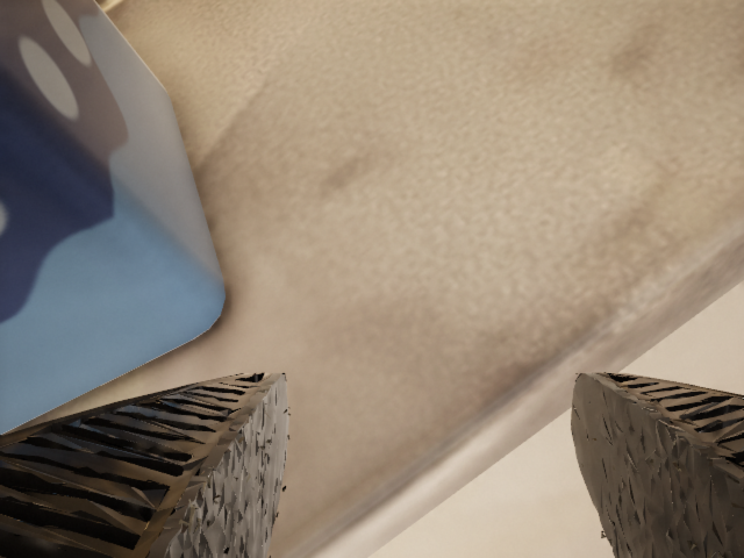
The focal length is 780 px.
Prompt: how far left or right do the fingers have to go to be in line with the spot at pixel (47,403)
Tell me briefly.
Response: Estimate: 72 millimeters left.

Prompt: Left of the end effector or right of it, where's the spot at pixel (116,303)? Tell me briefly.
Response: Left for the spot at pixel (116,303).

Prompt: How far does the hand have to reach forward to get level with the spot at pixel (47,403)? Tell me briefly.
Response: It's 46 millimeters.

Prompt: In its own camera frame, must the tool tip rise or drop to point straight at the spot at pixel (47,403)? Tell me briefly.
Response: It's down.

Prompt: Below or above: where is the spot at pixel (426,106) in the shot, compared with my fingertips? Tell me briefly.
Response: The spot at pixel (426,106) appears above the fingertips in the shot.

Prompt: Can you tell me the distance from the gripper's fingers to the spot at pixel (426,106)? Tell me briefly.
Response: Approximately 83 millimeters.

